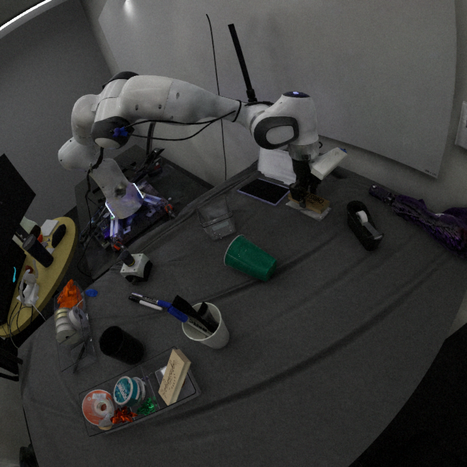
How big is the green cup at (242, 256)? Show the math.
True size ≈ 13.8 cm
Endpoints: (228, 245), (270, 277)
Size in pixels = sqrt((270 - 228)^2 + (277 - 245)^2) = 53 px
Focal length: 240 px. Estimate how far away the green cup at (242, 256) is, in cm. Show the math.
Depth = focal length * true size / size in pixels = 240 * 13.8 / 53 = 62.5 cm
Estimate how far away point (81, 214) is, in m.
1.222
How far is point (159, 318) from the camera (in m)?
0.637
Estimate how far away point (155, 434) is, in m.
0.410
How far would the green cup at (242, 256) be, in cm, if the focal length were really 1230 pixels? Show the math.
Depth = focal length * true size / size in pixels = 1230 * 13.8 / 53 = 320.3 cm
